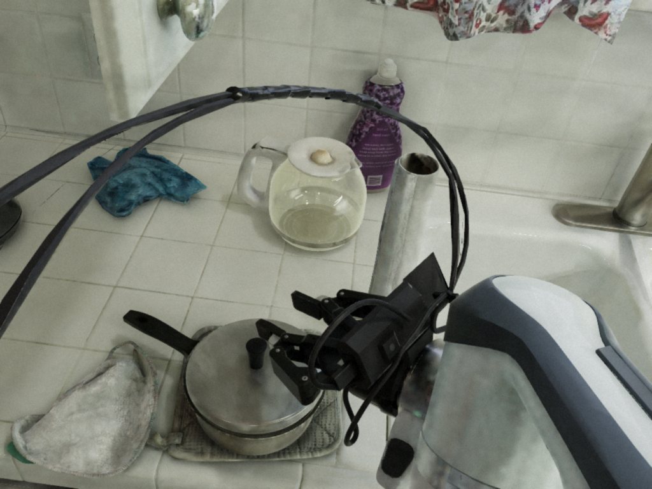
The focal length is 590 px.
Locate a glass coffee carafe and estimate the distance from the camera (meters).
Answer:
[332, 176], 0.848 meters

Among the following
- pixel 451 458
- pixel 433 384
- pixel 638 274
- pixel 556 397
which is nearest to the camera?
pixel 556 397

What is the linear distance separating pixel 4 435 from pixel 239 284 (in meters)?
0.346

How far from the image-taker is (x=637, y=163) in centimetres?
103.9

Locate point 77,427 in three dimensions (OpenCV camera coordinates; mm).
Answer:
(-272, 200, 648)

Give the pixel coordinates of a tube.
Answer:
(420, 176)

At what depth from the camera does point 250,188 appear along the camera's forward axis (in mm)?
956

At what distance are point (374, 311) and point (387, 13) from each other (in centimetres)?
61.7

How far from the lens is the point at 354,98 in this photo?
381 mm

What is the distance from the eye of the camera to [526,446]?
0.332 meters

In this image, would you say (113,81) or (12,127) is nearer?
(113,81)

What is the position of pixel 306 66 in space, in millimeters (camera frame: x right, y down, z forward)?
(-32, -294, 980)

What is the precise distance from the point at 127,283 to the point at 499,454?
0.644m

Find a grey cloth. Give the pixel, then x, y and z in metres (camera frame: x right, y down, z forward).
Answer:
[87, 416], at (-0.266, 0.192, 0.660)

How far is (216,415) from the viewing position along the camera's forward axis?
60.9 cm

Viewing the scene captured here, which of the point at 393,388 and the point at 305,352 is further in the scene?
the point at 305,352

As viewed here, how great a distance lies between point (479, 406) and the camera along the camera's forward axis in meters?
0.341

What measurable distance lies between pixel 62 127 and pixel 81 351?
1.736 feet

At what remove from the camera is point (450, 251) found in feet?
3.443

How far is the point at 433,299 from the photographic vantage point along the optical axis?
0.508 meters
